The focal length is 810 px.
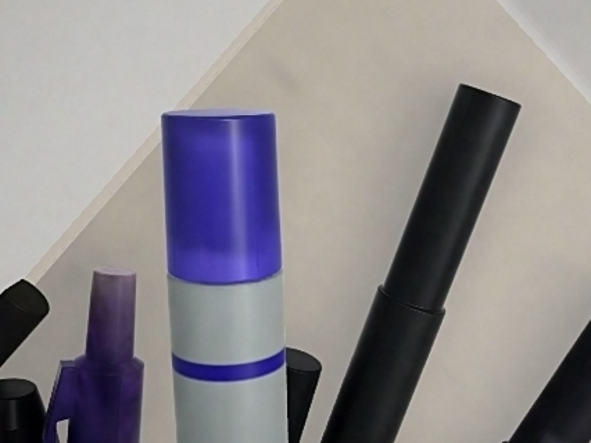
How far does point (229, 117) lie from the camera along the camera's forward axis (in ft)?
0.22

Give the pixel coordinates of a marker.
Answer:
(246, 270)

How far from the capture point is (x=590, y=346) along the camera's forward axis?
0.343 ft

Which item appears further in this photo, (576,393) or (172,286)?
(576,393)

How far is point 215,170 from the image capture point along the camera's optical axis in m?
0.07

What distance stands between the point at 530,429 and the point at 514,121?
0.137 feet

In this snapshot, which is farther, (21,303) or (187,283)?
(21,303)

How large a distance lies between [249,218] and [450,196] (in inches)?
1.53

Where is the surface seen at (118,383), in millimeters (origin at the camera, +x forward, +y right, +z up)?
(107, -23, -22)

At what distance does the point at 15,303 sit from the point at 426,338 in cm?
5.4

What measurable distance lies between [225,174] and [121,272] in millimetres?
45

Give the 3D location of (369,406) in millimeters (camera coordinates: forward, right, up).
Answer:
(105, 10, -25)

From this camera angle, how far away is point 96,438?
0.11m

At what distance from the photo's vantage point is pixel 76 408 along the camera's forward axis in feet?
0.35

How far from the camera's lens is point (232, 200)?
0.07 m

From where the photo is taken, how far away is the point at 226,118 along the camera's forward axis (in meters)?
0.07

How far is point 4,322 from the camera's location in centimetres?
10.7
